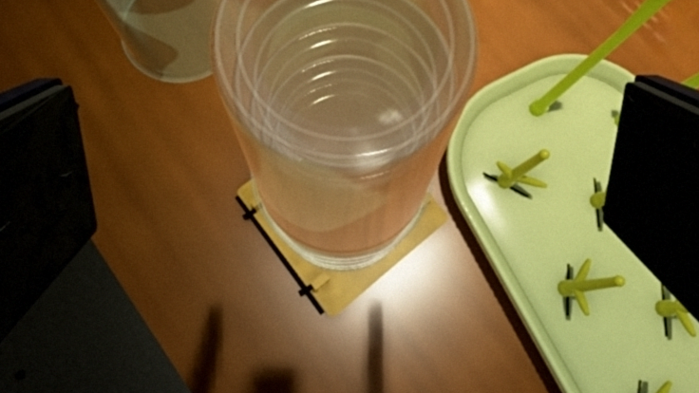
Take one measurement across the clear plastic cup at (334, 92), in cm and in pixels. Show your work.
True size ≈ 6.6 cm
Edge pixels: (233, 127), (479, 44)
Size in pixels = sqrt((479 - 233)^2 + (127 - 44)^2) = 260 px
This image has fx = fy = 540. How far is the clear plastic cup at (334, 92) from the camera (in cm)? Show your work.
Depth = focal length * true size / size in pixels = 540 * 6.6 / 260 = 13.7 cm
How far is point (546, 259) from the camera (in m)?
0.369
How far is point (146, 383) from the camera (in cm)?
58.7
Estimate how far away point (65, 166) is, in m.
0.081
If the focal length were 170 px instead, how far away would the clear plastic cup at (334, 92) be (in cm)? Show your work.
Depth = focal length * true size / size in pixels = 170 * 6.6 / 260 = 4.3 cm
